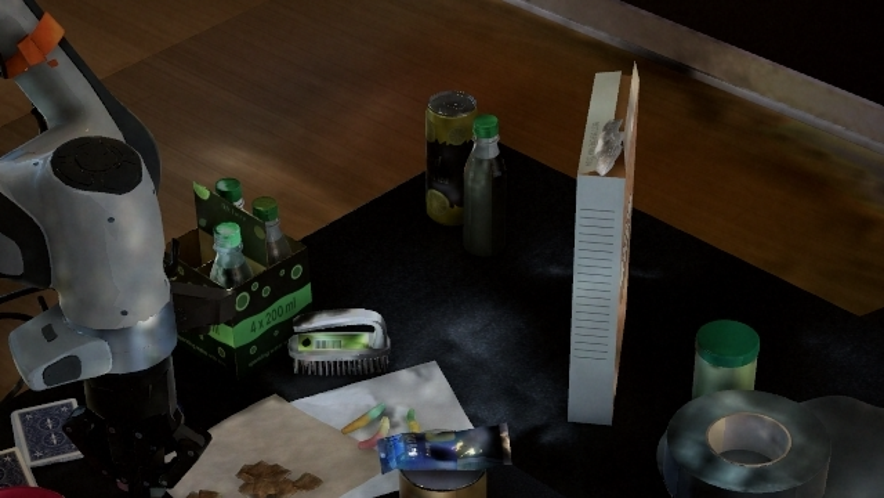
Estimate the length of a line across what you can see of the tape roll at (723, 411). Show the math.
Real size ≈ 15.5 cm
Edges: (665, 444), (831, 444)
Size in the image = 831 - 665 = 166 px
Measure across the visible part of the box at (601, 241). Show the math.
Real size ≈ 34.6 cm
Edges: (591, 423), (611, 72)
Size in the image = sqrt((611 - 591)^2 + (423 - 72)^2) = 352 px
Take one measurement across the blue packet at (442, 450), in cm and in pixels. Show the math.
Real size ≈ 12.0 cm
Edges: (380, 456), (509, 444)
Size in the image = sqrt((509 - 380)^2 + (456 - 444)^2) = 130 px
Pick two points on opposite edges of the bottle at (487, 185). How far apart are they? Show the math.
Real size ≈ 4.7 cm
Edges: (464, 185), (506, 186)
Size in the image = sqrt((506 - 464)^2 + (186 - 185)^2) = 42 px
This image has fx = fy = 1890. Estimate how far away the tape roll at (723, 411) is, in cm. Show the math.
Depth = focal length * real size / size in the image = 1890 * 15.5 / 166 = 176.5 cm
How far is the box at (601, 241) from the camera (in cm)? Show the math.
Depth = focal length * real size / size in the image = 1890 * 34.6 / 352 = 185.8 cm
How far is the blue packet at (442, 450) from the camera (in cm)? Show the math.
Depth = focal length * real size / size in the image = 1890 * 12.0 / 130 = 174.5 cm
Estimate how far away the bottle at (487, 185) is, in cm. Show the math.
Depth = focal length * real size / size in the image = 1890 * 4.7 / 42 = 211.5 cm
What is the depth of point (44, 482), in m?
1.809
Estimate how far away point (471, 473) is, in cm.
172.7
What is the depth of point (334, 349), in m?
1.929
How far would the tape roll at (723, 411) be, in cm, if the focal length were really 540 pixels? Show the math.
Depth = focal length * real size / size in the image = 540 * 15.5 / 166 = 50.4 cm
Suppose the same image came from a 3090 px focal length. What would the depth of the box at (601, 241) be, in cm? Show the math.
Depth = focal length * real size / size in the image = 3090 * 34.6 / 352 = 303.7 cm
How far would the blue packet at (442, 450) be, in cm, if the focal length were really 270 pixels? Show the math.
Depth = focal length * real size / size in the image = 270 * 12.0 / 130 = 24.9 cm
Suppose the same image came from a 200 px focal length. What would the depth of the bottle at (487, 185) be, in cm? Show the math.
Depth = focal length * real size / size in the image = 200 * 4.7 / 42 = 22.4 cm
